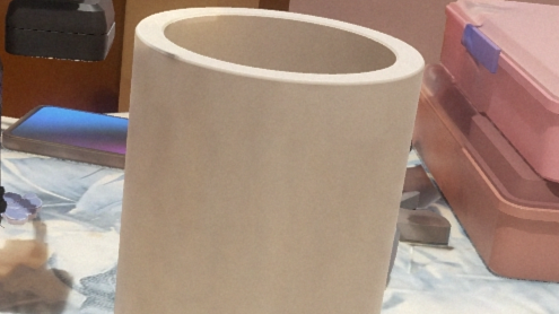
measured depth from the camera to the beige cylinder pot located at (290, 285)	33.5 cm
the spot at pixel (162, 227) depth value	33.9 cm
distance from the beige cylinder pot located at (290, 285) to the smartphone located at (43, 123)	39.2 cm
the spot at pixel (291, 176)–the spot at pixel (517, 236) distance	27.4 cm
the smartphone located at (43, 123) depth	68.5 cm
